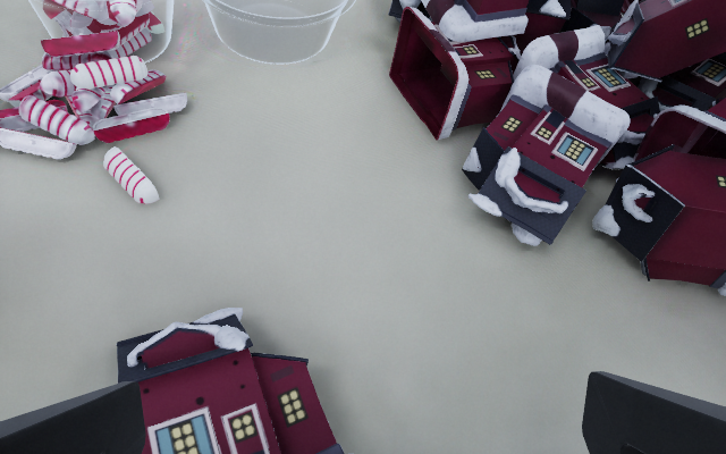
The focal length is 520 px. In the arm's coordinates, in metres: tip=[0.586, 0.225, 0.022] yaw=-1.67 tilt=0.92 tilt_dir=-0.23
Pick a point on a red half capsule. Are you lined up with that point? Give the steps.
Red half capsule: pixel (85, 45)
Where the gripper would land if lowered straight down: below the picture
Offset right in the picture ≈ -0.176 m
Offset up in the picture ≈ 0.292 m
Picture right, in the arm's axes = (cos(yaw), sin(yaw)) = (cos(-1.67), sin(-1.67)) = (-0.099, -0.995)
Picture up, in the arm's axes = (-sin(yaw), cos(yaw)) = (0.995, -0.099)
Move = offset right · picture right + offset up · picture up = -0.176 · (-0.099, -0.995) + 0.292 · (0.995, -0.099) = (0.308, 0.146) m
Target = tip + move = (0.586, 0.225) + (0.308, 0.146) = (0.894, 0.371) m
Length of the move = √(0.308² + 0.146²) = 0.341 m
Lined up (within 0.02 m)? 0.341 ≥ 0.02, so no
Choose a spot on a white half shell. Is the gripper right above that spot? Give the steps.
White half shell: pixel (160, 102)
Where the gripper would land if lowered straight down: below the picture
Offset right in the picture ≈ -0.126 m
Offset up in the picture ≈ 0.279 m
Picture right, in the arm's axes = (cos(yaw), sin(yaw)) = (cos(-1.67), sin(-1.67)) = (-0.099, -0.995)
Picture up, in the arm's axes = (-sin(yaw), cos(yaw)) = (0.995, -0.099)
Move = offset right · picture right + offset up · picture up = -0.126 · (-0.099, -0.995) + 0.279 · (0.995, -0.099) = (0.290, 0.098) m
Target = tip + move = (0.586, 0.225) + (0.290, 0.098) = (0.876, 0.323) m
Length of the move = √(0.290² + 0.098²) = 0.306 m
Lined up (within 0.02 m)? 0.306 ≥ 0.02, so no
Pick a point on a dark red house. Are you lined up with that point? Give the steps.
Dark red house: pixel (423, 77)
Where the gripper would land if lowered straight down: below the picture
Offset right in the picture ≈ 0.088 m
Offset up in the picture ≈ 0.357 m
Picture right, in the arm's axes = (cos(yaw), sin(yaw)) = (cos(-1.67), sin(-1.67)) = (-0.099, -0.995)
Picture up, in the arm's axes = (-sin(yaw), cos(yaw)) = (0.995, -0.099)
Move = offset right · picture right + offset up · picture up = 0.088 · (-0.099, -0.995) + 0.357 · (0.995, -0.099) = (0.347, -0.123) m
Target = tip + move = (0.586, 0.225) + (0.347, -0.123) = (0.933, 0.102) m
Length of the move = √(0.347² + (-0.123)²) = 0.368 m
Lined up (within 0.02 m)? 0.368 ≥ 0.02, so no
